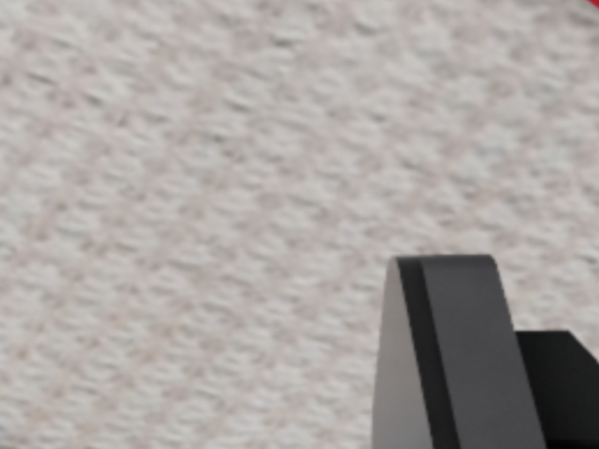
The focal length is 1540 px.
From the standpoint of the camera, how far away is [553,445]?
9.7 cm

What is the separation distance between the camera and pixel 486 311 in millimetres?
100

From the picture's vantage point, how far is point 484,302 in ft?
0.331

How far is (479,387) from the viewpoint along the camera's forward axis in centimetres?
9.4
